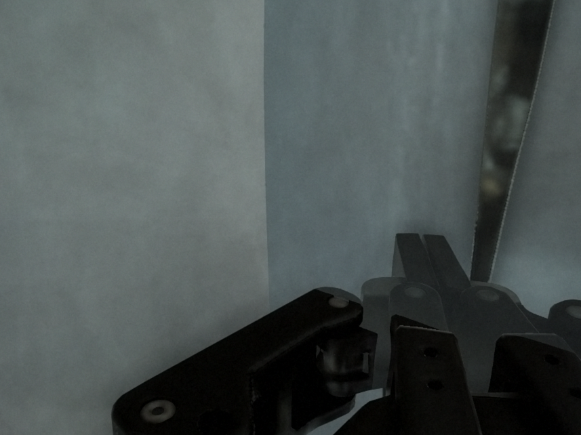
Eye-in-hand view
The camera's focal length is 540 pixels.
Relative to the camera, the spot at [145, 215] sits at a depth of 0.10m.
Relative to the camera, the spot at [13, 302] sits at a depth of 0.08m.
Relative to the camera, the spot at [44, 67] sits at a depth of 0.08m.
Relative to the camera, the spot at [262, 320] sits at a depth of 0.11m.
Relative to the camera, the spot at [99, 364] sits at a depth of 0.10m.
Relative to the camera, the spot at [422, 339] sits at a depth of 0.10m.
